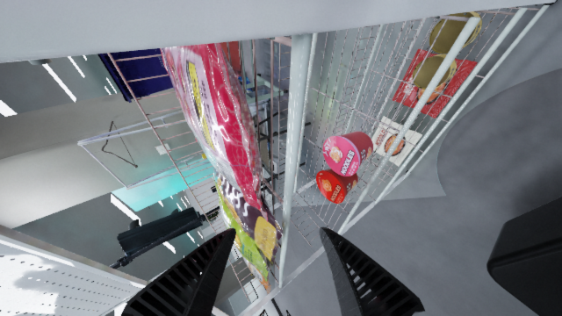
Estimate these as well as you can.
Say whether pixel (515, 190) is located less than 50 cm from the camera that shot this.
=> no
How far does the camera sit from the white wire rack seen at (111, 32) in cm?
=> 4.6 cm
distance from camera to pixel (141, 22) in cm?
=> 4.8 cm
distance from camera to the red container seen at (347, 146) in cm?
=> 34.0 cm
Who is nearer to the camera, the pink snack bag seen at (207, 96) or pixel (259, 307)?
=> the pink snack bag seen at (207, 96)
